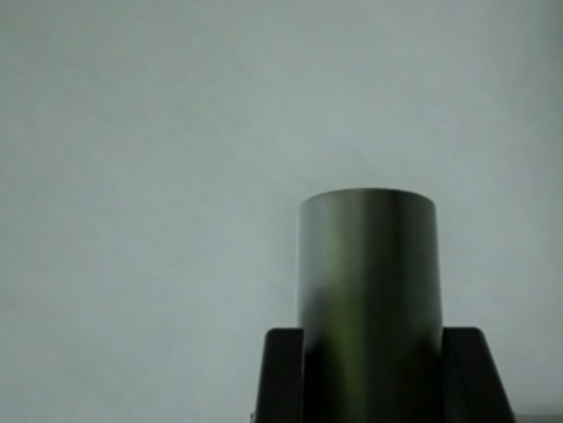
Find the real distance, not the image one, between point (154, 421) and point (304, 210).
Answer: 8.1 cm.
Can you estimate how far point (309, 399) is from point (42, 59)?
Answer: 11.2 cm.
Could you estimate how far point (255, 160) is from the camera?
Answer: 20.5 cm.
For point (154, 421) and point (309, 399), whose distance to the camera is larger?
Answer: Point (154, 421).
depth from camera for point (304, 210)
Answer: 15.0 cm.
Need depth of point (42, 59) from the camera.
Answer: 19.9 cm.
What's the distance to point (239, 39) from the camera position?
Answer: 20.5 cm.
What's the z-distance of point (55, 59) from the camera?
Answer: 20.0 cm.
